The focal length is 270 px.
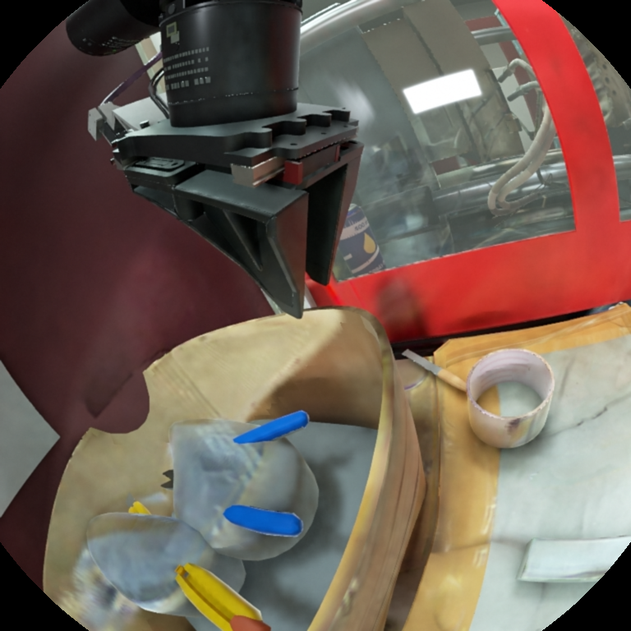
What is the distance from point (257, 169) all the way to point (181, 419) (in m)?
0.261

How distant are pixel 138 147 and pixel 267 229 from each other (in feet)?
0.252

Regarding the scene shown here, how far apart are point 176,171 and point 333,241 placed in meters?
0.087

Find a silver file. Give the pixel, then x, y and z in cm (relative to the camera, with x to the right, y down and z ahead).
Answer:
(462,384), at (16.1, 7.6, 25.5)

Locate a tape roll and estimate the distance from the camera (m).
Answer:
[523,428], 0.162 m

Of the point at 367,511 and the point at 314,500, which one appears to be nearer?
the point at 367,511

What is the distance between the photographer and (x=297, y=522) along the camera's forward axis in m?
0.093

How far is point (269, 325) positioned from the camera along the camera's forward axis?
0.608 feet

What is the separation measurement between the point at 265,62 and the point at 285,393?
0.755 feet

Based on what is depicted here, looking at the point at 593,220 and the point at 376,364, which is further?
the point at 593,220

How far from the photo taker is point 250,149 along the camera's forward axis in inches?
2.72

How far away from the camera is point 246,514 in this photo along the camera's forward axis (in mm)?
102

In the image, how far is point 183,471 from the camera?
0.140 metres

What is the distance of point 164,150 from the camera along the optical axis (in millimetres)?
77

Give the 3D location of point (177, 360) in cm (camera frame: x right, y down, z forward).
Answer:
(-13.8, 4.5, 24.0)

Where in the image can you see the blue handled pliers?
(256, 522)

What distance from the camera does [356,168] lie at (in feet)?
0.388

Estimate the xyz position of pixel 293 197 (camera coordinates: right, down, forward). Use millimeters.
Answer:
(-7, -40, 84)

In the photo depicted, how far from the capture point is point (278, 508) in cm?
10.9

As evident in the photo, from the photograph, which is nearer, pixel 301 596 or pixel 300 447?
pixel 301 596
